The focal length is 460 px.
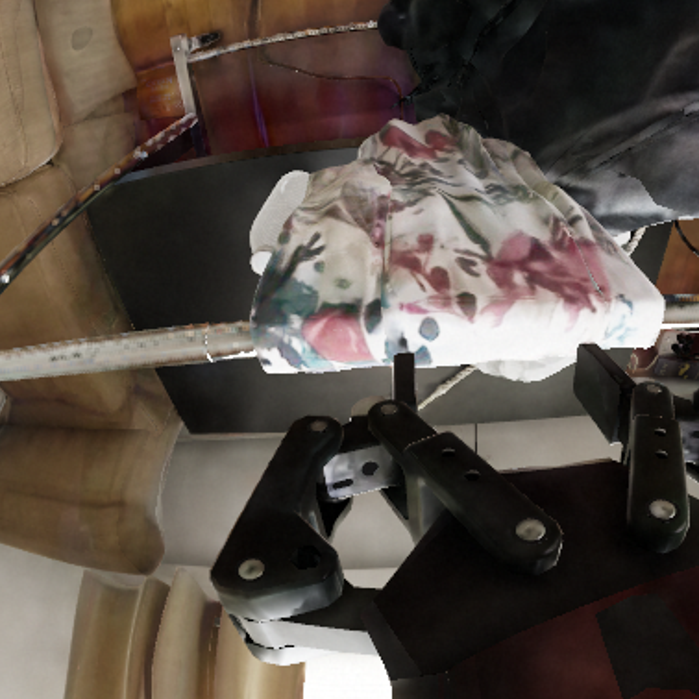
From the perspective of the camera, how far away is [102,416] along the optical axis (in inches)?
37.81

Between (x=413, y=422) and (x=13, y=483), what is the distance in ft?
3.901

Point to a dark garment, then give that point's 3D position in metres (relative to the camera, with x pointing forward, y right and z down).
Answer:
(588, 61), at (0.333, 0.216, -0.279)

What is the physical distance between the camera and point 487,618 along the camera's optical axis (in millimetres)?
60

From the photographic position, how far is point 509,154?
34.5 centimetres

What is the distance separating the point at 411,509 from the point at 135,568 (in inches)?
38.45

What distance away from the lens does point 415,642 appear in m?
0.059

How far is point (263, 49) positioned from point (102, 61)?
1.157 ft

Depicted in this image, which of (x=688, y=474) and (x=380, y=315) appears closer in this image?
(x=688, y=474)

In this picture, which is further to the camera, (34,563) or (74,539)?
(34,563)

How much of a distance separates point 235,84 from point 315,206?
827 mm

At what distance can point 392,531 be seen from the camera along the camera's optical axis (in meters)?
1.134

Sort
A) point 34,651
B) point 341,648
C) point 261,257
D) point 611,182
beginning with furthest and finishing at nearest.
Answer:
point 34,651 > point 261,257 > point 611,182 > point 341,648

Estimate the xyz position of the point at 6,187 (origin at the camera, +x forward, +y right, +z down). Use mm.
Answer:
(594, -587, -270)

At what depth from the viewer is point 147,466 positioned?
955mm

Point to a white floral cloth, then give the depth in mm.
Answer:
[439, 222], 227 mm

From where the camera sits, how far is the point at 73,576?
115.2cm

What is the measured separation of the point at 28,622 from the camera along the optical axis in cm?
103.1

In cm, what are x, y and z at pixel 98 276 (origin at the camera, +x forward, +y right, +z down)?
(79.8, -49.1, -14.2)
